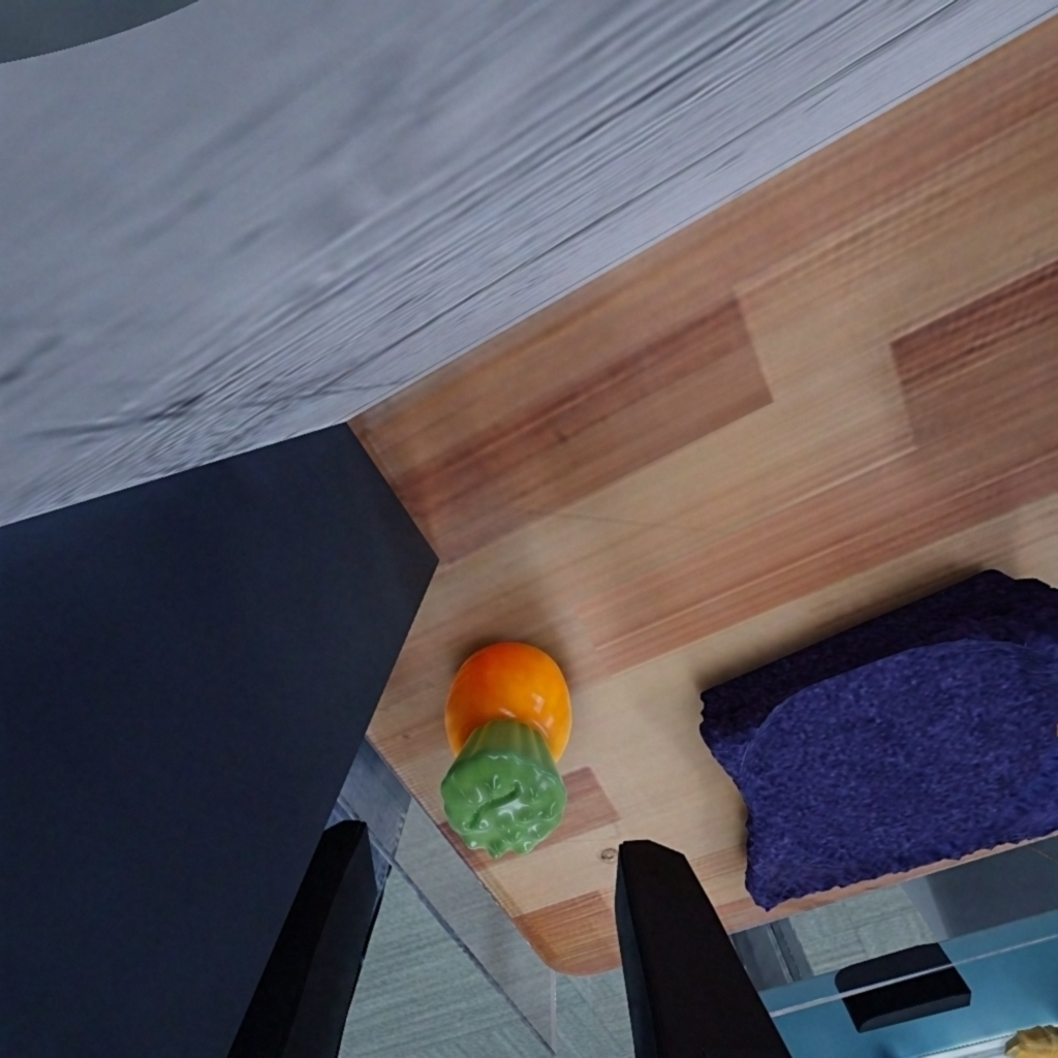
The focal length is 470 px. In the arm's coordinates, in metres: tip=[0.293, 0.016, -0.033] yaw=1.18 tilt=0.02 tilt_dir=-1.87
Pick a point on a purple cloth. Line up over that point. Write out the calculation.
Purple cloth: pixel (882, 769)
Going straight down, the gripper lands at: (498, 797)
Gap right in the picture: about 0.116 m
Gap up in the picture: about -0.021 m (measured in the arm's xy plane; from this camera angle, the point appears above the landing spot)
Picture right, in the arm's axes = (cos(yaw), sin(yaw)) = (cos(1.18), sin(1.18)) = (0.381, 0.925)
Picture up, in the arm's axes = (-sin(yaw), cos(yaw)) = (-0.925, 0.381)
Move = gap right * picture right + gap up * picture up = 0.116 * (0.381, 0.925) + (-0.021) * (-0.925, 0.381) = (0.064, 0.099) m
Goal = tip + move = (0.293, 0.016) + (0.064, 0.099) = (0.357, 0.115) m
Length of the move = sqrt(0.064^2 + 0.099^2) = 0.118 m
Lined up before the move (within 0.02 m)? 0.118 >= 0.02, so no
